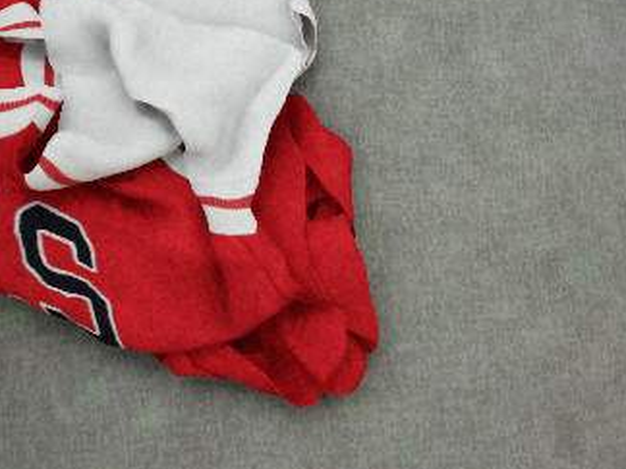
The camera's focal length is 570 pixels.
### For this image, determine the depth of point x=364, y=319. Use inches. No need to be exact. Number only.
9

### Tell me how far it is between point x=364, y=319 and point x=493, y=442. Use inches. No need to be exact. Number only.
3

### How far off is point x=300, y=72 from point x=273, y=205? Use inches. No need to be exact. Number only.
3

